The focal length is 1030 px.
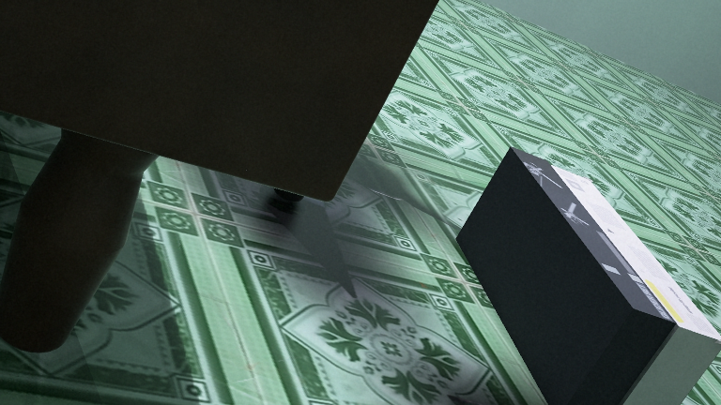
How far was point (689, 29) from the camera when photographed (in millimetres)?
3018

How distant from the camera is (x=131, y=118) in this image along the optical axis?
21.99 inches

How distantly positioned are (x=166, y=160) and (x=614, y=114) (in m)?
1.47

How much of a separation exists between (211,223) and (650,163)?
127.6 cm

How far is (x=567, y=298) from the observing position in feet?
3.11

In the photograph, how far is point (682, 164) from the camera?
2131 mm

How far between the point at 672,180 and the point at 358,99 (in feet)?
4.86

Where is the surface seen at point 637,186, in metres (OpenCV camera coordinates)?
(0.482, -0.029, 1.789)

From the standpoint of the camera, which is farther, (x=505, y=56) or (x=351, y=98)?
(x=505, y=56)

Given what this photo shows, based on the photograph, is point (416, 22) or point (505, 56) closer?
point (416, 22)

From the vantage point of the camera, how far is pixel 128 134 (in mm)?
563

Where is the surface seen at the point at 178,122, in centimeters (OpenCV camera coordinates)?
(-10.0, -4.4, 56.9)

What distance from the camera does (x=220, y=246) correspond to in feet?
2.94

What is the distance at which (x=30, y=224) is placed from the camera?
0.61 meters

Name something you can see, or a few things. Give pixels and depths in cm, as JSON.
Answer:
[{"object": "model kit box", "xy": [561, 279], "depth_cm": 96.3}]

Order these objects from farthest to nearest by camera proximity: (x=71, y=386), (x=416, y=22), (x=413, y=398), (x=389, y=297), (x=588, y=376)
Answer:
1. (x=389, y=297)
2. (x=588, y=376)
3. (x=413, y=398)
4. (x=71, y=386)
5. (x=416, y=22)

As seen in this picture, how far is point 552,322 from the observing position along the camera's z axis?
0.96 meters

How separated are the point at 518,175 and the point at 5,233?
1.784 feet
